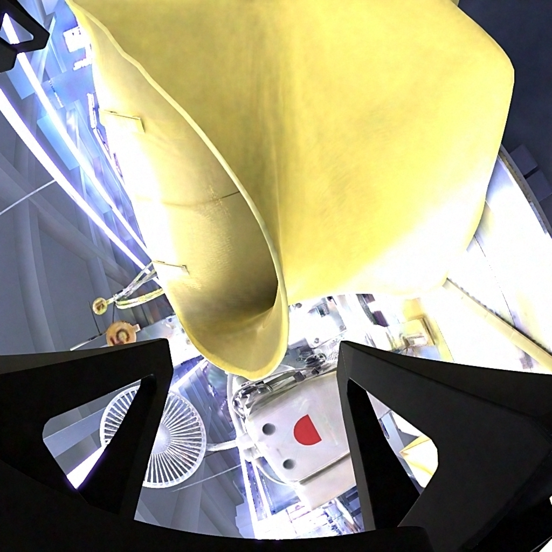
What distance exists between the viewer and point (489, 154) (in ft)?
0.49

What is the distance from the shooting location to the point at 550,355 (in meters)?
0.16

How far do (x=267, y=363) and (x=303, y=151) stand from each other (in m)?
0.13

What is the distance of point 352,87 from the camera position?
125 millimetres

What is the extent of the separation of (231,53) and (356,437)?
5.18 inches

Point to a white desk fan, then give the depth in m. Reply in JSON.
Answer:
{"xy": [169, 439], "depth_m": 0.413}

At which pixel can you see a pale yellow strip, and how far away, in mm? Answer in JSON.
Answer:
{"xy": [523, 343], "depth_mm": 191}

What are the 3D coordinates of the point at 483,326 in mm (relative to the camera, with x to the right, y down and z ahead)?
(228, 55, 243)

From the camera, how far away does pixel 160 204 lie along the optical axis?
24.6cm

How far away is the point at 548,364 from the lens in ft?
0.54

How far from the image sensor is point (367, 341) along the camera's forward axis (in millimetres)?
430

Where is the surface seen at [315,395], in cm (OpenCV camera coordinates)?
(4.5, 13.7, 29.5)

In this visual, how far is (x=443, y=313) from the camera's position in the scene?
299mm

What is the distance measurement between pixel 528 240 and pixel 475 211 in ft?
0.18

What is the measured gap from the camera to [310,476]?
0.27 meters

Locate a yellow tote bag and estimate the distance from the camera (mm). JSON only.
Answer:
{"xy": [350, 174], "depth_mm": 163}

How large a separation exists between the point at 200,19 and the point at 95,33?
0.13 metres

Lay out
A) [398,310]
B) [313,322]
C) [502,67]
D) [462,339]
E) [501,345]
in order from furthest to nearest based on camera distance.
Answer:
[313,322] > [398,310] > [462,339] > [501,345] > [502,67]

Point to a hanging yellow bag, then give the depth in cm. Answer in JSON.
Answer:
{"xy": [119, 298], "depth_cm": 96.8}

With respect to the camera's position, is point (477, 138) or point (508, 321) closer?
point (477, 138)

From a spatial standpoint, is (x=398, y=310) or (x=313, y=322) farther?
(x=313, y=322)
